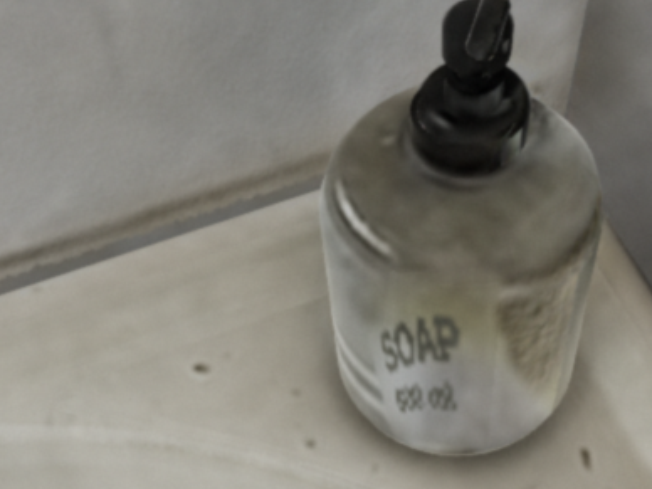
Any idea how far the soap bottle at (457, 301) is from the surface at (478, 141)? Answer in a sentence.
I get 41mm.
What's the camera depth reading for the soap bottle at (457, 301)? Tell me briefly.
Depth: 303mm.
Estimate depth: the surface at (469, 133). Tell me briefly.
291mm or so.
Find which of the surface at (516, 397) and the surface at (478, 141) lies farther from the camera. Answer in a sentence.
That would be the surface at (516, 397).
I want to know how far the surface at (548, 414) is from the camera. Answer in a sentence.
It's roughly 373mm from the lens.
